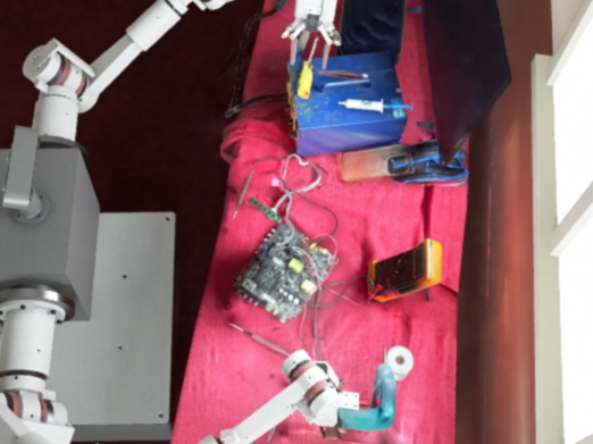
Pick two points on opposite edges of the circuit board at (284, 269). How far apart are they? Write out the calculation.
Actual span: about 18.0 cm
Edges: (259, 304), (307, 238)
Span in pixels = sqrt((307 - 259)^2 + (304 - 238)^2) = 82 px
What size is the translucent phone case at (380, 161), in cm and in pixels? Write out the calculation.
Actual span: about 16.5 cm
Edges: (341, 168), (412, 157)
Span in pixels = sqrt((412 - 341)^2 + (168 - 157)^2) = 72 px
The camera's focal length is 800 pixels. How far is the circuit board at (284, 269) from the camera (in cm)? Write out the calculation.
Depth = focal length * actual span / span in pixels = 800 * 18.0 / 82 = 175.6 cm
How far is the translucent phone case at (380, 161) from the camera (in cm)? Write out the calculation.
Depth = focal length * actual span / span in pixels = 800 * 16.5 / 72 = 183.3 cm
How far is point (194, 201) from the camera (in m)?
2.66
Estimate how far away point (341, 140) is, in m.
1.83
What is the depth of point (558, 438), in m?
1.14
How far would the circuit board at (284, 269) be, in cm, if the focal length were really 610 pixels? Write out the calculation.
Depth = focal length * actual span / span in pixels = 610 * 18.0 / 82 = 133.9 cm
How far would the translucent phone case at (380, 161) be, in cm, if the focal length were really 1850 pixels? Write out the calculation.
Depth = focal length * actual span / span in pixels = 1850 * 16.5 / 72 = 424.0 cm
